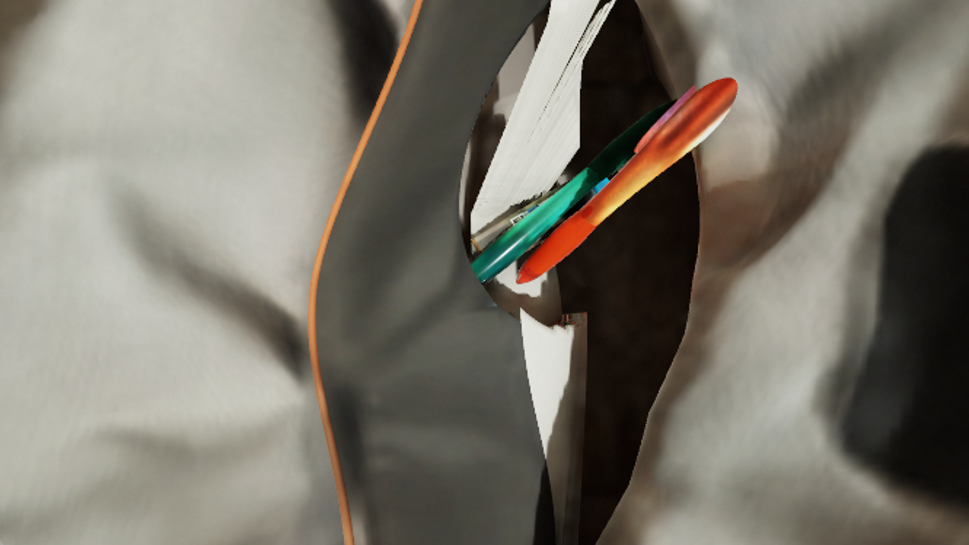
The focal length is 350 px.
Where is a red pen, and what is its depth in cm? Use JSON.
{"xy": [654, 153], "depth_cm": 11.8}
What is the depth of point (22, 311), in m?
0.07
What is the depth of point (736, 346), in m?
0.08
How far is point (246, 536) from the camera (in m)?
0.09
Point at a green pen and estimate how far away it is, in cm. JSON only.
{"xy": [513, 236], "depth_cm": 15.8}
